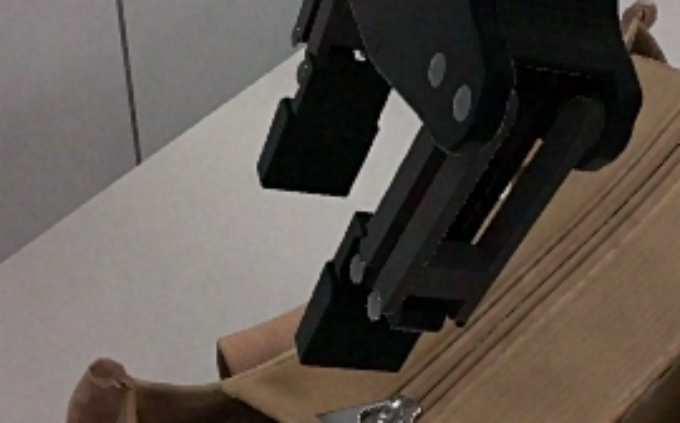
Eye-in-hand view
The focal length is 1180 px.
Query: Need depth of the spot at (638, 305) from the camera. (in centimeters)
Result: About 29.5 centimeters
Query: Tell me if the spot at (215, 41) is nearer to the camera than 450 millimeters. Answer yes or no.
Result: No
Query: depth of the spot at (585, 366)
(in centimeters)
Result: About 27.9 centimeters
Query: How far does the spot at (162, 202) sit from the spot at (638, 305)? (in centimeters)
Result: About 34.5 centimeters
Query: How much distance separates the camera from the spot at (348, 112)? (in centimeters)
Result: About 23.2 centimeters
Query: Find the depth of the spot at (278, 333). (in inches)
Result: About 11.8 inches
